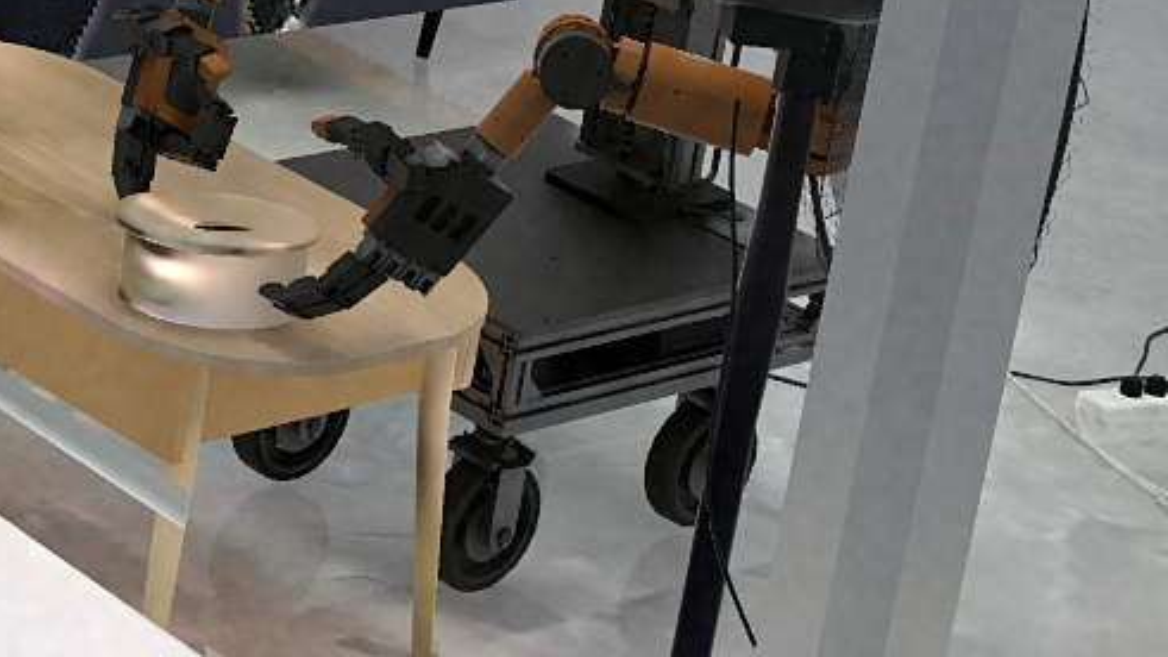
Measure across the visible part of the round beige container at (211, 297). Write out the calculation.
True size ≈ 8.1 cm
Opposite edges: (209, 328), (214, 255)
Size in the image = √((214 − 209)² + (328 − 255)²) = 73 px
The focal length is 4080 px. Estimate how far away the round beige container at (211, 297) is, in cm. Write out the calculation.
Depth = focal length × true size ÷ size in the image = 4080 × 8.1 ÷ 73 = 452.7 cm
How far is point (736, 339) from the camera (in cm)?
397.0
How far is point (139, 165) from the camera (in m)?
4.551
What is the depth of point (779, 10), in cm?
386.2
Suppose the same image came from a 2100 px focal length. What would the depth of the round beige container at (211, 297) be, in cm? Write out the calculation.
Depth = focal length × true size ÷ size in the image = 2100 × 8.1 ÷ 73 = 233.0 cm
